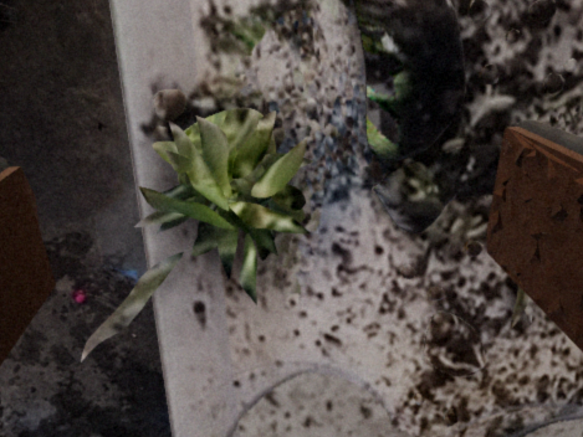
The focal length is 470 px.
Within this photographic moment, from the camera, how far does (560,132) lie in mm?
78

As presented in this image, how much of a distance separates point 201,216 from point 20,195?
8.4 cm

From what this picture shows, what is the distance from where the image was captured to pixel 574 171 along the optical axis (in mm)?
68

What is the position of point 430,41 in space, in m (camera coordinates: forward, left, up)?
(0.175, -0.051, 0.064)

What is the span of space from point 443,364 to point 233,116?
0.481ft

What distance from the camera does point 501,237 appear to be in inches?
3.54

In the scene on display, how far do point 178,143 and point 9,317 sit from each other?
9.0 cm

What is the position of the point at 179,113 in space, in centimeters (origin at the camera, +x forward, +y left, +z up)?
(18.2, 4.3, 4.0)

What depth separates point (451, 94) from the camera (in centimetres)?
18.8

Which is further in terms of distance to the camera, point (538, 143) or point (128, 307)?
point (128, 307)

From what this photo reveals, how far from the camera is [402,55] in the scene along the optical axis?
0.18 m

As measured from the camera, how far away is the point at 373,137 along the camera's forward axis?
0.639 ft

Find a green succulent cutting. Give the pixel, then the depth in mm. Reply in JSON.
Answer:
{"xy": [246, 169], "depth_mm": 176}

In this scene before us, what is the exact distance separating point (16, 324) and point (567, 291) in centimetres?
8.6

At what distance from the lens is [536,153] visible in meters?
0.08

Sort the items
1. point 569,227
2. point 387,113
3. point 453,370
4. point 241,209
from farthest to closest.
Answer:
point 453,370
point 387,113
point 241,209
point 569,227

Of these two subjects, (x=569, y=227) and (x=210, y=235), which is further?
(x=210, y=235)

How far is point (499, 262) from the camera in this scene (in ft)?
0.30
